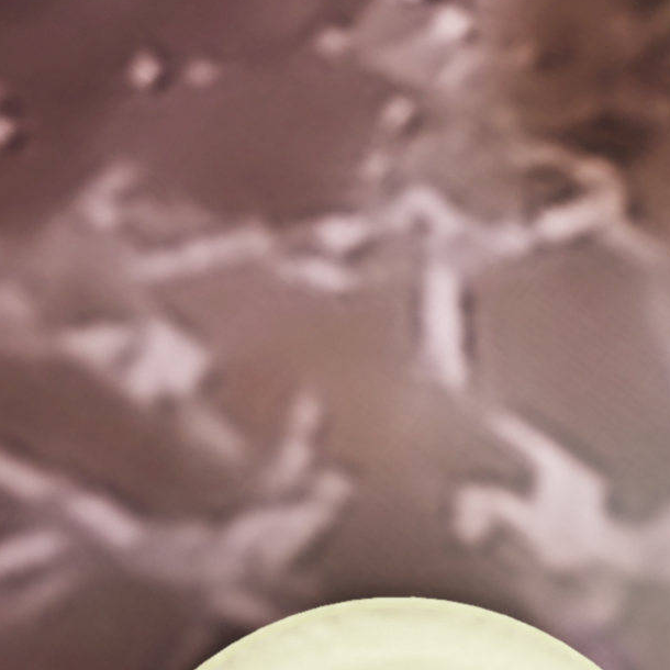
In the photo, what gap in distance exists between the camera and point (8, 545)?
0.14m

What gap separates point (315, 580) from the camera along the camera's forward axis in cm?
13.5

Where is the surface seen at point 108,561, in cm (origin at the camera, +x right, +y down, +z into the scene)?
(-2.3, 2.3, 13.7)

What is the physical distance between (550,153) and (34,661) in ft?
0.26

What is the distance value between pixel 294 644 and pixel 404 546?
0.95 inches

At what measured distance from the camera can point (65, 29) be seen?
160 mm

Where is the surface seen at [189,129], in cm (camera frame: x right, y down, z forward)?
(-1.7, -2.4, 15.4)

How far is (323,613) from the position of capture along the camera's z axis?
0.13 meters

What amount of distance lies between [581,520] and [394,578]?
2.1 centimetres

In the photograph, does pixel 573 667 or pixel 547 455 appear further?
pixel 547 455

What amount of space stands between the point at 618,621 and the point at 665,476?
16 millimetres

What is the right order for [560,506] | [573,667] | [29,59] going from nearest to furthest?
1. [573,667]
2. [560,506]
3. [29,59]

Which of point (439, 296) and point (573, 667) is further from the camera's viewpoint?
point (439, 296)

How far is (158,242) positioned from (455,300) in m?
0.03

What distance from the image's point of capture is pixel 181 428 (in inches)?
5.57

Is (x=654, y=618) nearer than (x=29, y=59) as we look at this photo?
Yes

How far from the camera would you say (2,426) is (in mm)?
142

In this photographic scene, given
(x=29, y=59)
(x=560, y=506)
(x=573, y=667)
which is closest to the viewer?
(x=573, y=667)

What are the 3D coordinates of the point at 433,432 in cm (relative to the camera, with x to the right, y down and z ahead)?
(1.1, 1.1, 14.1)

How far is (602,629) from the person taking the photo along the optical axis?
13.3 centimetres

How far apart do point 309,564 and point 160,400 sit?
2.4cm

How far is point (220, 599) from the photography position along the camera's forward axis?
135 millimetres

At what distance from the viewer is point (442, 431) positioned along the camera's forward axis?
0.461 ft
